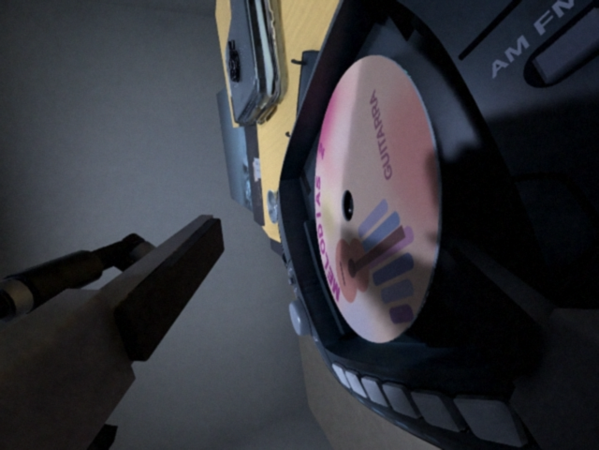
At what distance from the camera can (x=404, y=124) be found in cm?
7.5

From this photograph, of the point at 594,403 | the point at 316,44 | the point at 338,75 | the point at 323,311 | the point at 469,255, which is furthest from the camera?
the point at 316,44

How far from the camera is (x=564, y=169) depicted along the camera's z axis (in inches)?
1.63

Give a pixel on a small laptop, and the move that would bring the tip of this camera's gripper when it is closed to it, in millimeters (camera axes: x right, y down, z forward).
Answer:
(251,51), offset (-95, -326, 388)

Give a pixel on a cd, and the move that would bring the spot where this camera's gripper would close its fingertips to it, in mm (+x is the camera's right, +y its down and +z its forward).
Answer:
(376,127), offset (22, -38, 5)

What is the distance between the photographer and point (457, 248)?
64 mm

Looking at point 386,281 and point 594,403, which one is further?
point 386,281

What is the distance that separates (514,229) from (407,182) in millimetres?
31

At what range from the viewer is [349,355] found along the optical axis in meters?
0.130

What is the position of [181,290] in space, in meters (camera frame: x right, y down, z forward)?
(-0.028, 0.015, 0.060)

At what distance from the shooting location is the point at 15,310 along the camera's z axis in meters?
0.290

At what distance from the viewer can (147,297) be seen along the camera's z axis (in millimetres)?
48

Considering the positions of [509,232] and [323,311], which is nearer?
[509,232]

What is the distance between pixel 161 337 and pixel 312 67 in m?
0.418

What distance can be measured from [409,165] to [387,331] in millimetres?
58

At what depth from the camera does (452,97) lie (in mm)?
80

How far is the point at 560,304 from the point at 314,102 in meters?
0.131

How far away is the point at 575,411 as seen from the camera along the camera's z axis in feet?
0.113

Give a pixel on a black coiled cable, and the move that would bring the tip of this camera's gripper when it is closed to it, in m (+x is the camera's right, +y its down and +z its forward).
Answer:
[235, 73], offset (-0.147, -0.337, 0.476)

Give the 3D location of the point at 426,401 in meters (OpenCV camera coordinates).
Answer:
(0.037, 0.052, 0.075)
